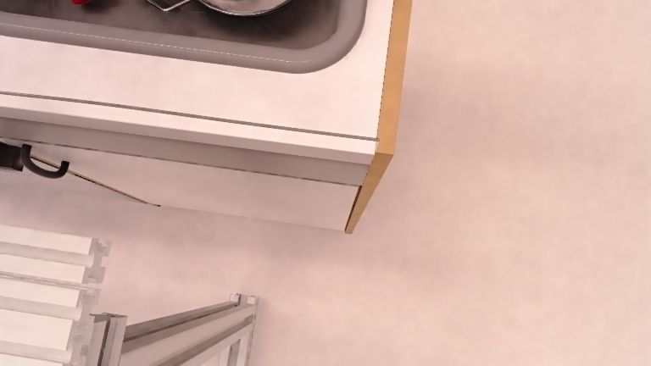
Seen from the camera, the point at (41, 146) lies at a depth of 15.9 inches.
The z-distance from the camera to the point at (224, 80) is 11.1 inches.
The estimated depth of the point at (395, 59) from the camera is 11.2 inches.
Comparing the point at (102, 6) and the point at (214, 63), the smaller distance from the camera belongs to the point at (214, 63).
The depth of the point at (320, 180) is 15.2 inches.
From the point at (41, 146) to the point at (123, 187) it is 8.1 inches.
